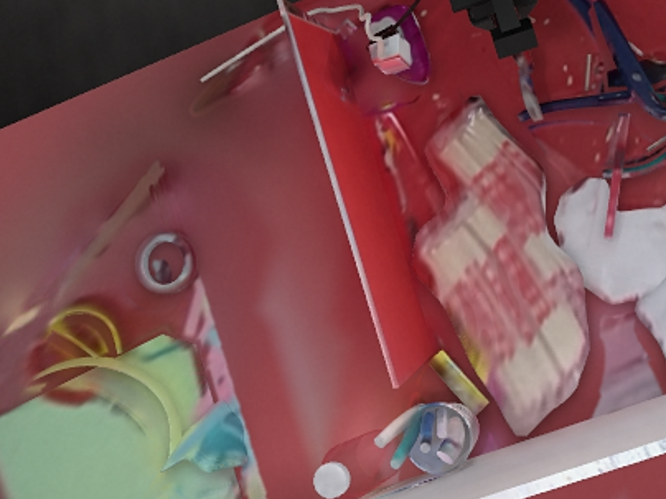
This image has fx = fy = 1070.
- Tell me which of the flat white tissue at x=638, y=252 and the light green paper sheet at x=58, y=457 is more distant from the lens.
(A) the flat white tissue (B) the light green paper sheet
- B
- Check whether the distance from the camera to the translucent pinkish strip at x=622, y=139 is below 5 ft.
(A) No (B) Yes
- B
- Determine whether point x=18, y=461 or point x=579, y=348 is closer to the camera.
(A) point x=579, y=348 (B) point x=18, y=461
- A
